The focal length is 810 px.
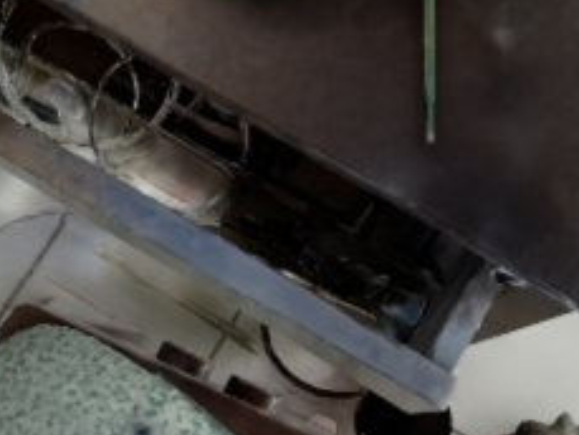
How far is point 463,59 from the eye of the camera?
421 mm

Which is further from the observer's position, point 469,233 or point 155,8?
point 155,8

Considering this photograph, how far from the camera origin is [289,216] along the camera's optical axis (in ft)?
1.871

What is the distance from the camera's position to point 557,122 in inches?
16.19

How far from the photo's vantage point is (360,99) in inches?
16.46

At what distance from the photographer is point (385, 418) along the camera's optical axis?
115.8 centimetres

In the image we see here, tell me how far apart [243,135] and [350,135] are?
14.5cm

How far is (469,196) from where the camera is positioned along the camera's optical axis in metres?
0.405

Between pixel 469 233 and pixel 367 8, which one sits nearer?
pixel 469 233

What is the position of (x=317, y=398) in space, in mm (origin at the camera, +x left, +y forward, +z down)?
(-41, 1174, 266)

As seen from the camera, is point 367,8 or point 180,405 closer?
point 367,8

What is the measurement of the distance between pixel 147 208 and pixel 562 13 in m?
0.242

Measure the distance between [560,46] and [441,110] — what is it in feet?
0.237

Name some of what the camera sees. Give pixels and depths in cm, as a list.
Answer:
- wooden bench drawer [395,370]: 40.9 cm

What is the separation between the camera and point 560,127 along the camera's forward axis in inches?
16.17

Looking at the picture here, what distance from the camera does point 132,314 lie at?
121.1cm

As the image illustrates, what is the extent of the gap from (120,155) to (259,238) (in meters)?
0.120

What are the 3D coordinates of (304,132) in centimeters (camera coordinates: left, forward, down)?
(-0.8, 41.5, -4.3)
